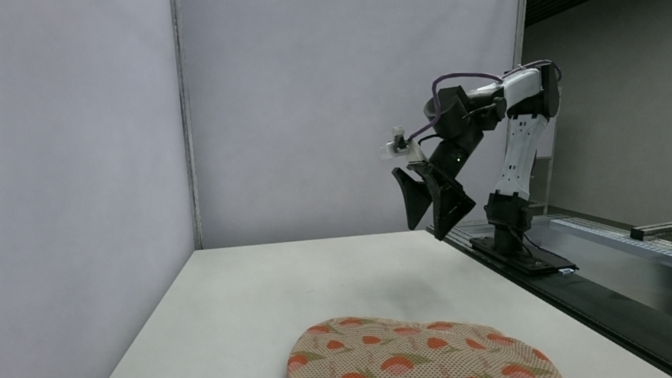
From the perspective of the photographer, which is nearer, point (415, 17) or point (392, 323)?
point (392, 323)

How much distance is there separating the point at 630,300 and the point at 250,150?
35.37 inches

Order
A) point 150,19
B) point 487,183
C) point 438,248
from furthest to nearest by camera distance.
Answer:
point 487,183, point 438,248, point 150,19

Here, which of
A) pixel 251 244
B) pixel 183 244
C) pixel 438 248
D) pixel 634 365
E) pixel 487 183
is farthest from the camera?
pixel 487 183

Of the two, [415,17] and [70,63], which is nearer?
[70,63]

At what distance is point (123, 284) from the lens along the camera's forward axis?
426mm

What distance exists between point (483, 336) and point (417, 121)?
0.689 meters

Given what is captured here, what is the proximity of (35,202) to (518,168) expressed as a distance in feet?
2.646

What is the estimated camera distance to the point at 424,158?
1.595ft

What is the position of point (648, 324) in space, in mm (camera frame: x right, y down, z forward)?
(505, 219, 465)

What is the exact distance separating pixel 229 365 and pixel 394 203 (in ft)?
2.246

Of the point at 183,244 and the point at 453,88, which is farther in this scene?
the point at 183,244

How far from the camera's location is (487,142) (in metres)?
0.999

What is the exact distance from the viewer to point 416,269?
0.663 m

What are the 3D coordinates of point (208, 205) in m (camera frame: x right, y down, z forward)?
(-0.368, 0.046, 0.829)

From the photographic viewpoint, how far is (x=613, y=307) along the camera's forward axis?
0.512m

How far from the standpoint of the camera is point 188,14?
74.9cm

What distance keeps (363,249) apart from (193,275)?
16.40 inches

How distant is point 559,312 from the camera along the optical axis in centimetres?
49.7

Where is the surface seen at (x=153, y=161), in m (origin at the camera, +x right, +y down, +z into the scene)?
(-0.358, -0.054, 0.566)

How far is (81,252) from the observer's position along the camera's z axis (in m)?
0.339

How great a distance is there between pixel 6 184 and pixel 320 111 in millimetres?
686

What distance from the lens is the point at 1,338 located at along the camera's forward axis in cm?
23.5
